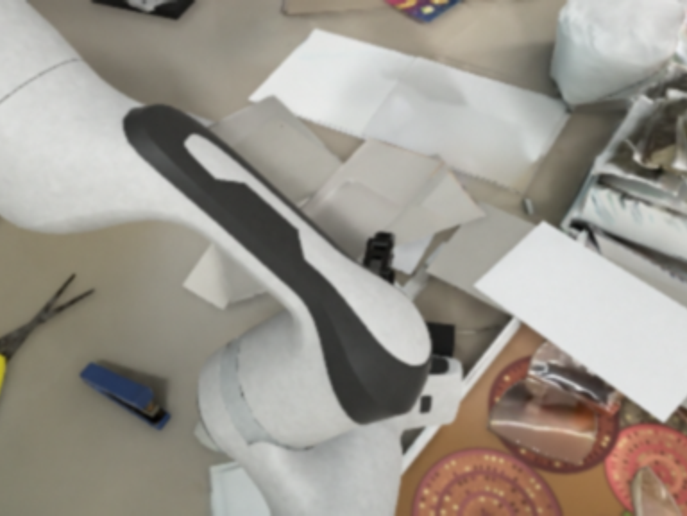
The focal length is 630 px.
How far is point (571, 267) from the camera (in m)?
0.712
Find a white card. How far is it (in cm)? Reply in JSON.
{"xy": [607, 319], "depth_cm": 67.0}
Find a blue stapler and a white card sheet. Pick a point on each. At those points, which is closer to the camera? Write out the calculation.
Blue stapler: at (129, 395), depth ≈ 66.7 cm
White card sheet: at (389, 108), depth ≈ 94.7 cm
Depths: 66.7 < 94.7
Closer: blue stapler
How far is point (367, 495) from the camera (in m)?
0.440
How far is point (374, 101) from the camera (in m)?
0.961
